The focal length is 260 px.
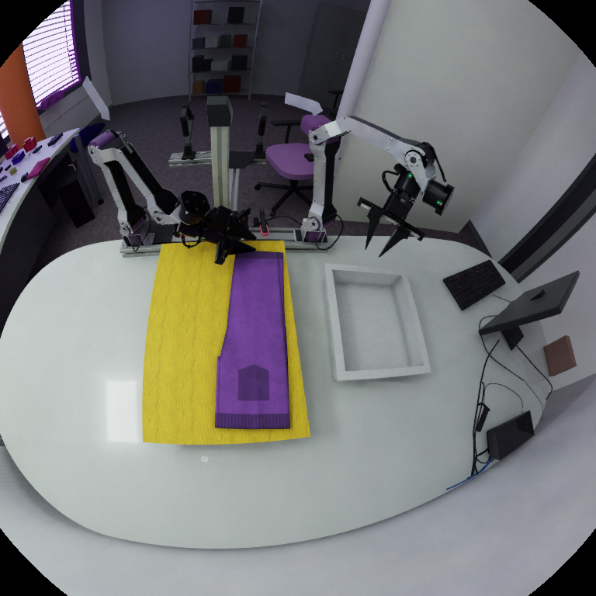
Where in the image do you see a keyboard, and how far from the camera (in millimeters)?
[474, 278], 952 millimeters

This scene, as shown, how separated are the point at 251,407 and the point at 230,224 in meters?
0.44

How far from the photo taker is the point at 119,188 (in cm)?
52.4

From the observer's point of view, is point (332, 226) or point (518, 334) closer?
point (518, 334)

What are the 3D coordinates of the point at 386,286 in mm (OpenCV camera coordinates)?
(304, -39, 853)

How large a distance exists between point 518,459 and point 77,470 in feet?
4.34

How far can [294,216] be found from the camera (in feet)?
6.62

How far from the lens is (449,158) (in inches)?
61.31

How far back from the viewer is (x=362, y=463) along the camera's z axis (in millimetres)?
562

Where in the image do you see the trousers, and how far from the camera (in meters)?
(257, 312), 0.607 meters

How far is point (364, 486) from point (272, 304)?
532 mm

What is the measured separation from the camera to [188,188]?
2.01m

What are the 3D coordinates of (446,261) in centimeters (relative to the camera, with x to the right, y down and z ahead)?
(64.6, -15.7, 99.5)

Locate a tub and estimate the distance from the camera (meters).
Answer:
(380, 297), 0.825 meters

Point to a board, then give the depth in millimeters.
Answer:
(179, 369), 515 millimeters

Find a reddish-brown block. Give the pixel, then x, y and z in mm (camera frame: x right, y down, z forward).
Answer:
[559, 359], at (1243, 294, 760)

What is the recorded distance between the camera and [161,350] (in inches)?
20.69

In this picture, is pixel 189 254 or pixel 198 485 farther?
pixel 189 254

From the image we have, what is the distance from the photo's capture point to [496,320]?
30.50 inches

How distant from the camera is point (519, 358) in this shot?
817 mm

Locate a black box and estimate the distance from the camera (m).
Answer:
(504, 443), 0.574 m

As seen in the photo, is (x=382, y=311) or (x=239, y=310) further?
(x=382, y=311)

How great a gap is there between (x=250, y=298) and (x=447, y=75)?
1727 millimetres
